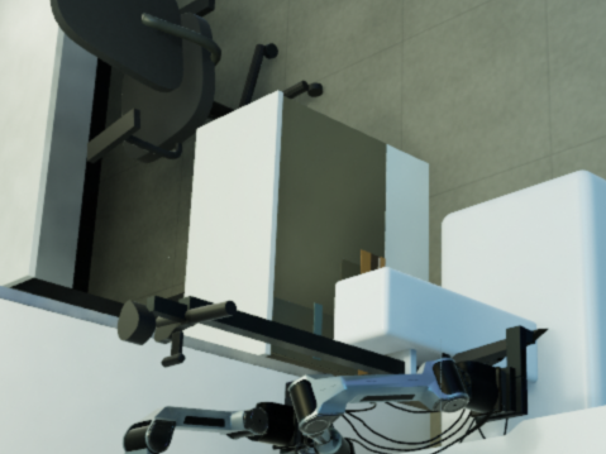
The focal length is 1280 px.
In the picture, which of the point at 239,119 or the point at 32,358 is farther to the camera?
the point at 239,119

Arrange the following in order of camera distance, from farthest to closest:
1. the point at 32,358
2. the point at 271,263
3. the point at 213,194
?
the point at 213,194 > the point at 271,263 > the point at 32,358

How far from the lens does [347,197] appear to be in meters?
3.77

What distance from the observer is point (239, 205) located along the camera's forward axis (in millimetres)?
3654

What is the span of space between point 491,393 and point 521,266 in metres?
0.75

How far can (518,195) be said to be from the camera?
3319 mm

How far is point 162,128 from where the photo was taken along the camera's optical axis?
173.67 inches

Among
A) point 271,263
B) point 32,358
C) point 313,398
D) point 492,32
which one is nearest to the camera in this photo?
point 313,398

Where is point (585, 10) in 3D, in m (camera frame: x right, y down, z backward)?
(0.836, -0.641, -3.771)

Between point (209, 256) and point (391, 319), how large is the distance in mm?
1028

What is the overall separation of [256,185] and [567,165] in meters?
0.89

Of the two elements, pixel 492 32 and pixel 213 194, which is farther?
pixel 492 32

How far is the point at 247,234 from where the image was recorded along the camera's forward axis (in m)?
3.59

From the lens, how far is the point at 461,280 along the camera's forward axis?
11.096 feet

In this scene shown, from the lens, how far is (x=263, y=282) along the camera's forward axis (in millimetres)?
3473

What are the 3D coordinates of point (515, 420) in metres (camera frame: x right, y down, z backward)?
(0.521, 0.474, -3.115)

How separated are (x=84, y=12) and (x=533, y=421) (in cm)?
207.5

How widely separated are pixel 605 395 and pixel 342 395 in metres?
0.87

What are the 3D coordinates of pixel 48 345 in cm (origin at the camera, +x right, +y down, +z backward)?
(-58.5, 27.4, -297.6)

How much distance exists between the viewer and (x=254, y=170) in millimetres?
3648

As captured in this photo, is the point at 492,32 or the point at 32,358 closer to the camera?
the point at 32,358

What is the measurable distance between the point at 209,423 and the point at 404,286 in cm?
52.6

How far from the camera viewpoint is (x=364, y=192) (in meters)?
3.83
